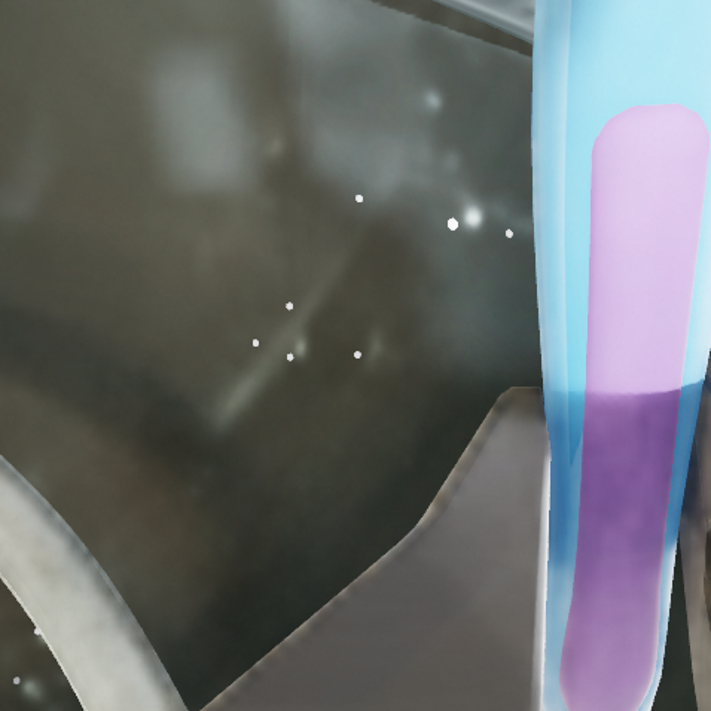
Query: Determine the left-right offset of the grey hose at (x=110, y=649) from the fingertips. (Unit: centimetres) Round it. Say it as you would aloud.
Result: eight centimetres to the left
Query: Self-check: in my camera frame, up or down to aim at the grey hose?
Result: down
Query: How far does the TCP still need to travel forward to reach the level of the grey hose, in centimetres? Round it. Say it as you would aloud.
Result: nine centimetres
